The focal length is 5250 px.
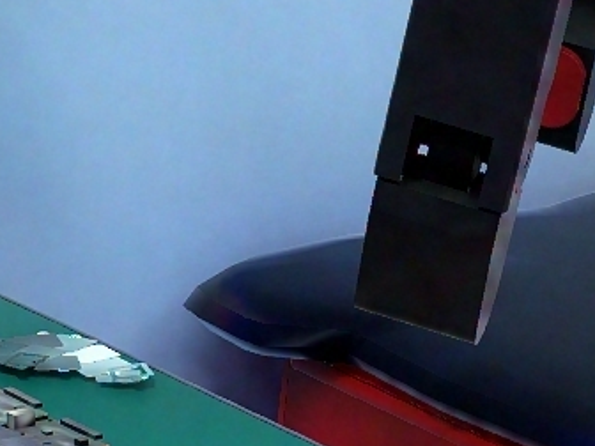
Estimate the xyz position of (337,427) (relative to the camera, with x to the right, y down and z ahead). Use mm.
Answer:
(22, 115, 2948)

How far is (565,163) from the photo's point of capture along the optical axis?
319.2 cm

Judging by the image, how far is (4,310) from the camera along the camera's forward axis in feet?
6.606

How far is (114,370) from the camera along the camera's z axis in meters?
1.932

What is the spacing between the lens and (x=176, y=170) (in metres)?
3.028

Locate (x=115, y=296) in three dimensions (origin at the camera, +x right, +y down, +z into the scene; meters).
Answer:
(-0.104, 0.042, 3.024)

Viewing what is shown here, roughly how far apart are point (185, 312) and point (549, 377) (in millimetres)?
321

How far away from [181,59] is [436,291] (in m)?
1.482

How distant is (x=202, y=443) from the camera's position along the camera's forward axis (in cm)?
185.7

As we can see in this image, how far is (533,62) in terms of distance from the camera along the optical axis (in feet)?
4.896

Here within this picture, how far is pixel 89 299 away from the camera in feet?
9.889

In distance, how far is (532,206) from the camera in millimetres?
3185

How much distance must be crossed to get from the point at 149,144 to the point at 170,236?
59mm

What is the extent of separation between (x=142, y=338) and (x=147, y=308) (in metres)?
0.018

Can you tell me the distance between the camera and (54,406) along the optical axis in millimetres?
1899

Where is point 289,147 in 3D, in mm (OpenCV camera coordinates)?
(-5, -44, 3071)

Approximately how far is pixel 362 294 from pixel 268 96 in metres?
1.508
